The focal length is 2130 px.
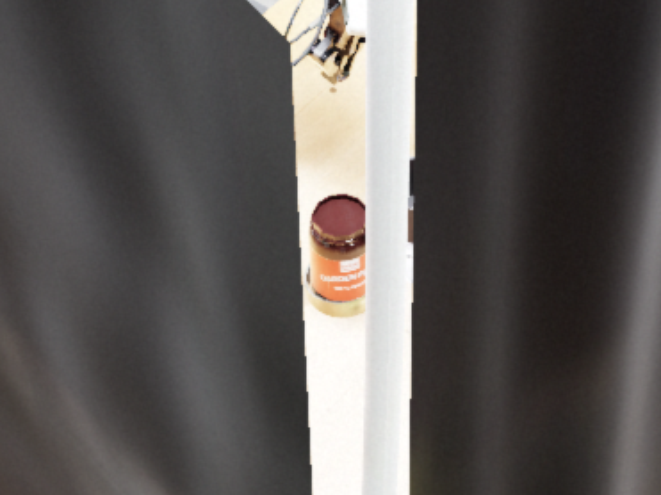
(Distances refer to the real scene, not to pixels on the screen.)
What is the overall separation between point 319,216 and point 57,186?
100.7 cm

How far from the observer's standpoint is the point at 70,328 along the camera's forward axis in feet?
4.655

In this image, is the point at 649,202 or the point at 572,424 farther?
the point at 572,424

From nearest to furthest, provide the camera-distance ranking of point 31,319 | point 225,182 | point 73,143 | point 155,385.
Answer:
point 225,182 < point 73,143 < point 155,385 < point 31,319

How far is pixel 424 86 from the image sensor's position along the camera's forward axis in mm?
1191

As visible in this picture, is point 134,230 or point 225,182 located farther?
point 134,230

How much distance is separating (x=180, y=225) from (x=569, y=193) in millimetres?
315

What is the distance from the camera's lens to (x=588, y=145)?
1.334 metres

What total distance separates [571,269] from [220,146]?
45.8 centimetres

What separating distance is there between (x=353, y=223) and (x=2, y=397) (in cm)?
66.2

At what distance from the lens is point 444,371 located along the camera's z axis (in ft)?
4.653

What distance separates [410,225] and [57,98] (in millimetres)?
1202

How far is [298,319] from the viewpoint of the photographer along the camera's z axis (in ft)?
3.461

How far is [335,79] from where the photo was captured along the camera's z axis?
2407 millimetres

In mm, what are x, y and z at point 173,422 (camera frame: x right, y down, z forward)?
(-100, 112, 1357)

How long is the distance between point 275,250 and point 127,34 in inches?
5.50

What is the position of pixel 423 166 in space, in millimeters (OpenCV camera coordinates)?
(54, -47, 1243)

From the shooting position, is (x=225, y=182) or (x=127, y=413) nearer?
(x=225, y=182)

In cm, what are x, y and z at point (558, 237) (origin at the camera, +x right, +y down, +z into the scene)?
(14.8, -0.6, 139.7)

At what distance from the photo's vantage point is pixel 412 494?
1502 millimetres

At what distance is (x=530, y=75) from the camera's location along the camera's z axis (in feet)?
4.130

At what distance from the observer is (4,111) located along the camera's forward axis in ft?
4.226

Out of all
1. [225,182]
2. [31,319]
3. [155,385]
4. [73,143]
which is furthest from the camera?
[31,319]
